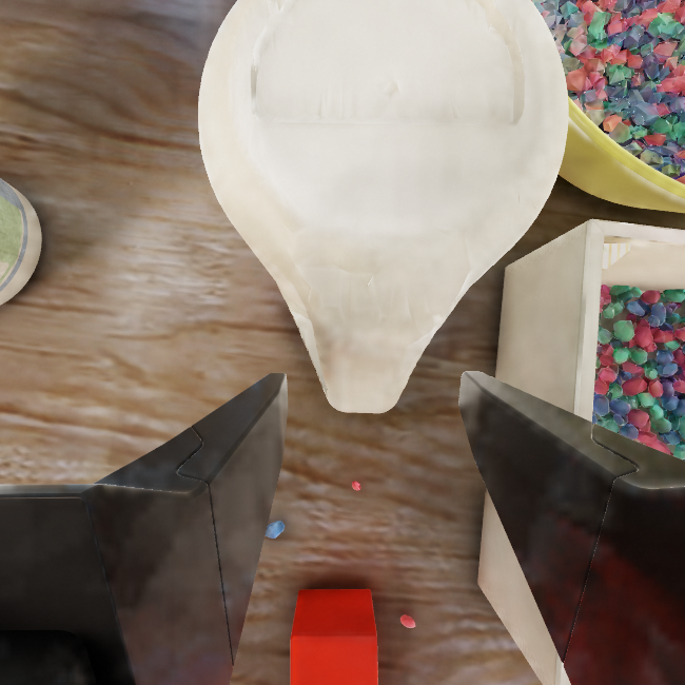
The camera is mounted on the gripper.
Prompt: Looking at this photo, what's the depth of the cream container located at [450, 135], in cm?
Response: 8 cm

Prompt: Do you think the spot at pixel [611, 674] or the red block located at [324, 627] is closer to the camera?
Response: the spot at pixel [611, 674]

Prompt: What's the distance between the cream container located at [450, 135] and the red block located at [324, 627], in cm?
Response: 16 cm

Prompt: The spot at pixel [509, 266] or the spot at pixel [421, 222], farther from camera?
Response: the spot at pixel [509, 266]

Prompt: Next, the distance between the spot at pixel [70, 349] and the spot at pixel [509, 266]. [cm]
Response: 19 cm

Prompt: What's the camera-distance offset of the spot at pixel [391, 595] beyond the spot at pixel [191, 464], in cm?
Response: 12 cm

